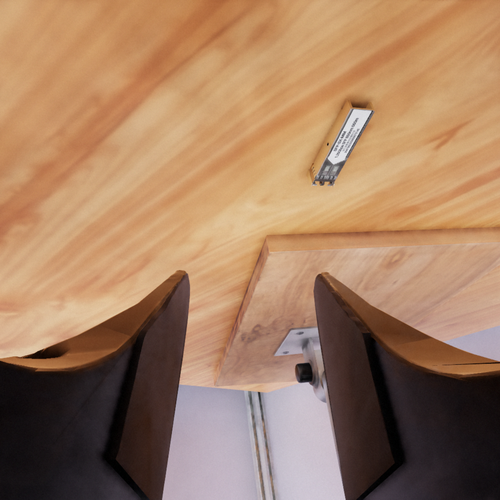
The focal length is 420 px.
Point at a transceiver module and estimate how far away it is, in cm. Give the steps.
Location: (344, 140)
Edges: (327, 136), (352, 150)
Size in pixels = √((352 - 327)² + (150 - 136)²) = 29 px
True size ≈ 1.5 cm
Depth = focal length · true size / size in pixels = 420 · 1.5 / 29 = 21.7 cm
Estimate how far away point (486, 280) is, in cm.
44.5
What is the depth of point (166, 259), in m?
0.310
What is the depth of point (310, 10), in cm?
15.9
